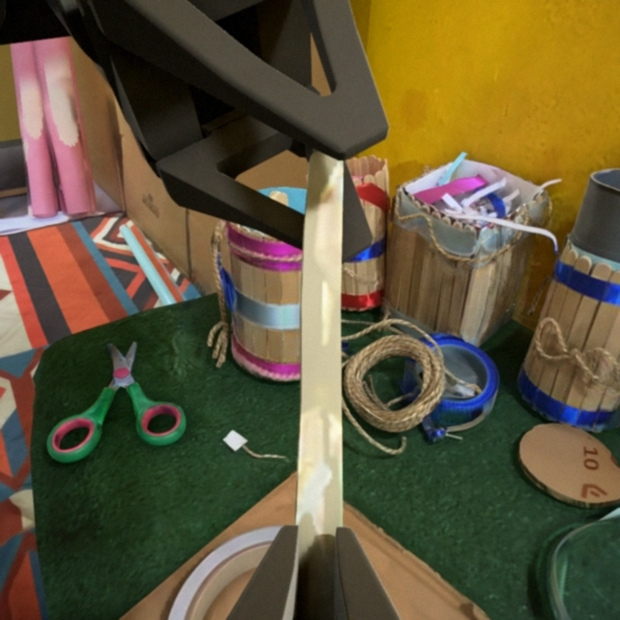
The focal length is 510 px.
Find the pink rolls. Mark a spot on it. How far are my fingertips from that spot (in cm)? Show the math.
Where the fingertips would meet: pixel (316, 550), depth ≈ 10.3 cm
Pink rolls: pixel (43, 111), depth ≈ 119.3 cm
Forward = object depth − fingertip depth = 119.3 − 10.3 = 109.0 cm
Right of the fingertips ≈ -62.0 cm
Down from the fingertips ≈ -50.9 cm
Distance = √(forward² + right² + down²) = √(109.0² + (-62.0)² + (-50.9)²) = 135.3 cm
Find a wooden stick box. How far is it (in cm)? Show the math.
Pixel: (424, 270)
Edge pixels: (391, 230), (527, 263)
Size in the image = √((527 − 391)² + (263 − 230)²) = 140 px
True size ≈ 10.9 cm
Distance = focal length × true size / size in the image = 510 × 10.9 / 140 = 39.7 cm
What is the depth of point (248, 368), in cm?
38.4
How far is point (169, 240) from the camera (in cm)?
111.6
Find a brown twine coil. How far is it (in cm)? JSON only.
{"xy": [352, 374], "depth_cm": 36.2}
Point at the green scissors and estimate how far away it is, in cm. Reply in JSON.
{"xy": [123, 373], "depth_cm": 38.3}
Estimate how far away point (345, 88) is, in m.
0.121
